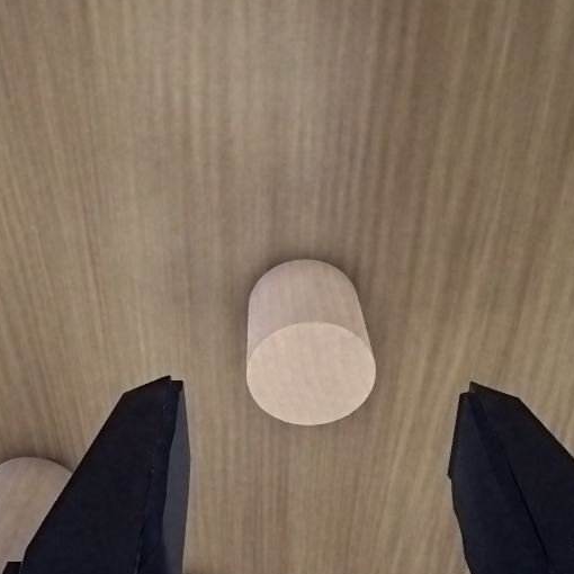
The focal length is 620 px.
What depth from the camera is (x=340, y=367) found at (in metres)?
0.139

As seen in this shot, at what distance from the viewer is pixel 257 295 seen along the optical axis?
6.10 inches

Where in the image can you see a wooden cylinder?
(315, 331)

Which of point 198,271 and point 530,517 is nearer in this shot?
point 530,517

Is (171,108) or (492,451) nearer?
(492,451)

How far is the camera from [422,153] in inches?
5.76

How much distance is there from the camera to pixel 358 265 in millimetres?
161

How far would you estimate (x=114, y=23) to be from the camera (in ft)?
0.424

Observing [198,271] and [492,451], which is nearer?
[492,451]

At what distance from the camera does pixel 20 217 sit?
15.0 cm

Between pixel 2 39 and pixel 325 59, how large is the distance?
0.229ft

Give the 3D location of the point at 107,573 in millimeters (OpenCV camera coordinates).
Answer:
(-23, 37, 79)

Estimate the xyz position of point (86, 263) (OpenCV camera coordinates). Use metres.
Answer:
(-0.052, -0.006, 0.157)

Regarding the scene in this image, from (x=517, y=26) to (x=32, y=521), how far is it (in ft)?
0.574

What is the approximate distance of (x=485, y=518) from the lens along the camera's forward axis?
0.104 m

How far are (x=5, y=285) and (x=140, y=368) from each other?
4.3 centimetres

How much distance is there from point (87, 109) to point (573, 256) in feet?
0.411

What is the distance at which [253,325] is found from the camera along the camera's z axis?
0.476ft
